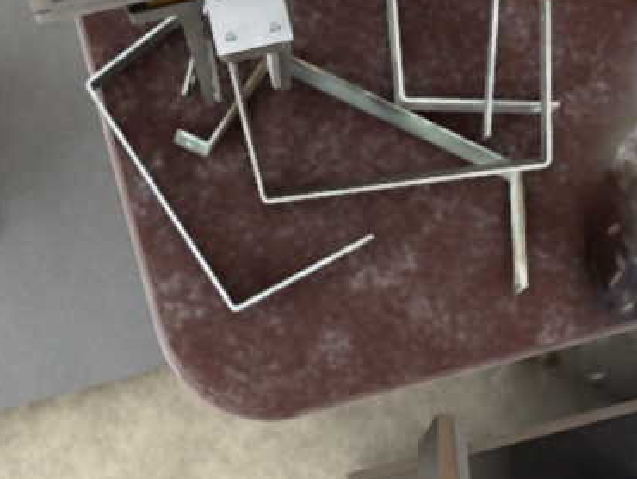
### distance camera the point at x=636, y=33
Maybe 57.6cm.

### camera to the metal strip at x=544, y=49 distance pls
The camera is 51.8cm from the metal strip at x=544, y=49.

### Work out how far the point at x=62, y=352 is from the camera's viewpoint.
89.8cm, roughly.

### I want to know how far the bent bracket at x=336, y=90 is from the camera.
Somewhere near 55.3cm.

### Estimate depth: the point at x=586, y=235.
The depth is 56.2cm.

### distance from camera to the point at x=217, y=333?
The depth is 54.3cm.

